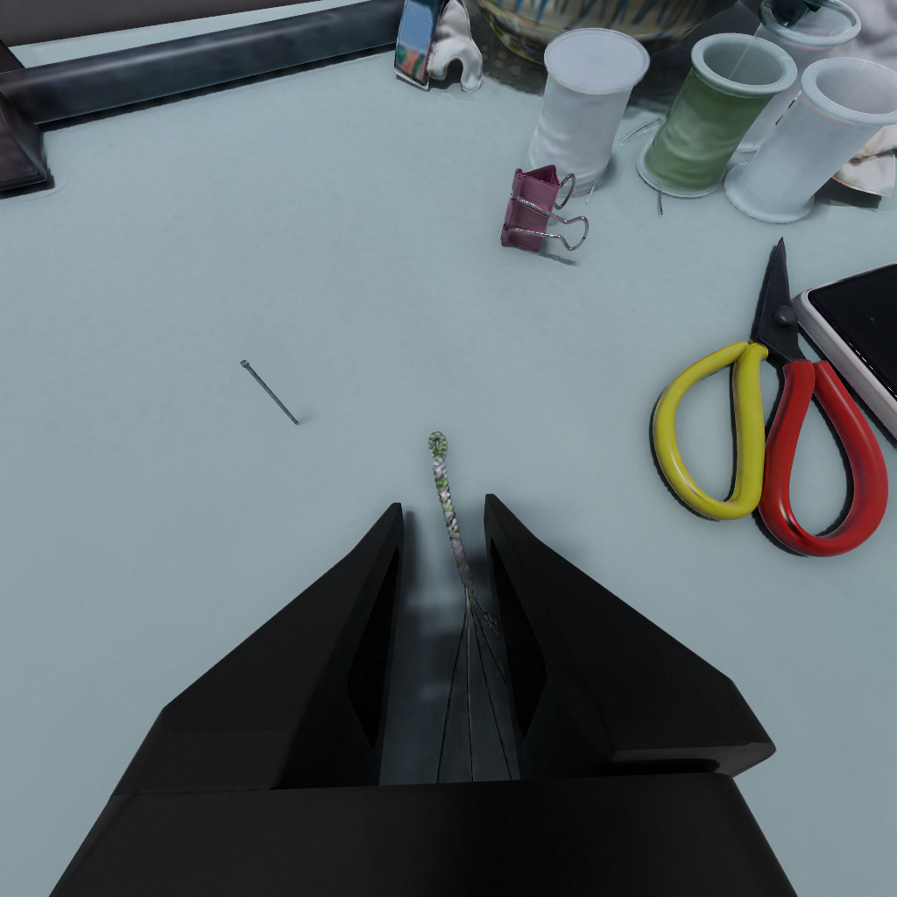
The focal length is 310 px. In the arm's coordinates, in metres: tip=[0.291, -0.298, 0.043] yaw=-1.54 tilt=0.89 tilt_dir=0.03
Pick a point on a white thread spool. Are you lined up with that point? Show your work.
White thread spool: at (579, 146)
Spot straight below the gripper: (443, 514)
Offset right in the image ≈ 0.076 m
Offset up in the image ≈ 0.184 m
Image right, in the arm's axes = (cos(yaw), sin(yaw)) = (cos(-1.54), sin(-1.54)) = (0.031, -1.000)
Image up, in the arm's axes = (-sin(yaw), cos(yaw)) = (1.000, 0.031)
Move = offset right × image right + offset up × image up = 0.076 × (0.031, -1.000) + 0.184 × (1.000, 0.031) = (0.186, -0.070) m
Target = tip + move = (0.291, -0.298) + (0.186, -0.070) = (0.477, -0.368) m
Distance to move = √(0.186² + (-0.070)²) = 0.199 m
Lined up (within 0.02 m)? 0.199 ≥ 0.02, so no
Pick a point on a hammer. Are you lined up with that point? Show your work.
Hammer: at (48, 98)
Spot straight below the gripper: (443, 514)
Offset right in the image ≈ -0.230 m
Offset up in the image ≈ 0.251 m
Image right, in the arm's axes = (cos(yaw), sin(yaw)) = (cos(-1.54), sin(-1.54)) = (0.031, -1.000)
Image up, in the arm's axes = (-sin(yaw), cos(yaw)) = (1.000, 0.031)
Move = offset right × image right + offset up × image up = -0.230 × (0.031, -1.000) + 0.251 × (1.000, 0.031) = (0.244, 0.238) m
Target = tip + move = (0.291, -0.298) + (0.244, 0.238) = (0.535, -0.060) m
Distance to move = √(0.244² + 0.238²) = 0.341 m
Lined up (within 0.02 m)? 0.341 ≥ 0.02, so no
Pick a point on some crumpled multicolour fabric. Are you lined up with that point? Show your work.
Crumpled multicolour fabric: at (412, 66)
Spot straight below the gripper: (443, 514)
Offset right in the image ≈ -0.014 m
Offset up in the image ≈ 0.295 m
Image right, in the arm's axes = (cos(yaw), sin(yaw)) = (cos(-1.54), sin(-1.54)) = (0.031, -1.000)
Image up, in the arm's axes = (-sin(yaw), cos(yaw)) = (1.000, 0.031)
Move = offset right × image right + offset up × image up = -0.014 × (0.031, -1.000) + 0.295 × (1.000, 0.031) = (0.295, 0.023) m
Target = tip + move = (0.291, -0.298) + (0.295, 0.023) = (0.586, -0.275) m
Distance to move = √(0.295² + 0.023²) = 0.296 m
Lined up (within 0.02 m)? 0.296 ≥ 0.02, so no
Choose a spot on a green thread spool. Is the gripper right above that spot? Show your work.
Green thread spool: at (723, 110)
Spot straight below the gripper: (443, 514)
Offset right in the image ≈ 0.140 m
Offset up in the image ≈ 0.183 m
Image right, in the arm's axes = (cos(yaw), sin(yaw)) = (cos(-1.54), sin(-1.54)) = (0.031, -1.000)
Image up, in the arm's axes = (-sin(yaw), cos(yaw)) = (1.000, 0.031)
Move = offset right × image right + offset up × image up = 0.140 × (0.031, -1.000) + 0.183 × (1.000, 0.031) = (0.187, -0.134) m
Target = tip + move = (0.291, -0.298) + (0.187, -0.134) = (0.478, -0.432) m
Distance to move = √(0.187² + (-0.134)²) = 0.230 m
Lined up (within 0.02 m)? 0.230 ≥ 0.02, so no
